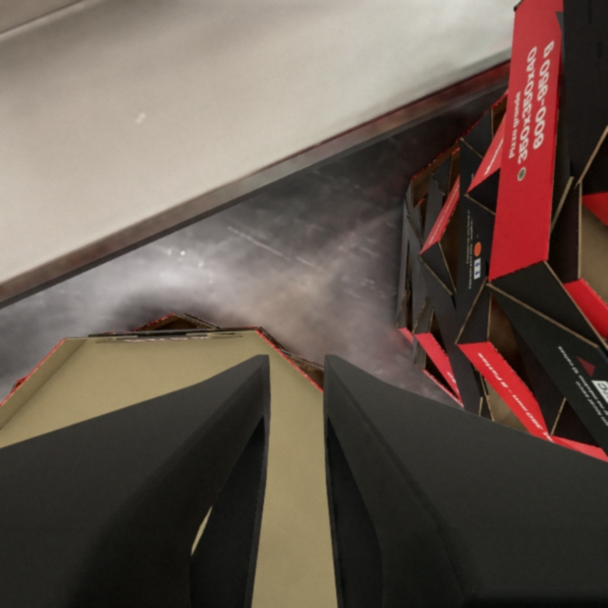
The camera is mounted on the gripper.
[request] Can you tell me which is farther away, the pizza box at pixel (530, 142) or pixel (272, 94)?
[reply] pixel (272, 94)
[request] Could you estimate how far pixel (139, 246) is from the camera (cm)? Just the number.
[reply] 46.7
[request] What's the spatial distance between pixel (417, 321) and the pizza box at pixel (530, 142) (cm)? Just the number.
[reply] 19.4
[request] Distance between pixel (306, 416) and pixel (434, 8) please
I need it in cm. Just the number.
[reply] 33.3
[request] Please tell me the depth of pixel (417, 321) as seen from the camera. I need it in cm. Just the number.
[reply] 37.0
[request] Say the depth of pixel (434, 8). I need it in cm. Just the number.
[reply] 32.9
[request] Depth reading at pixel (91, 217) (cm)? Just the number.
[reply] 30.9
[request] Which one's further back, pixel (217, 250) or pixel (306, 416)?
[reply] pixel (217, 250)
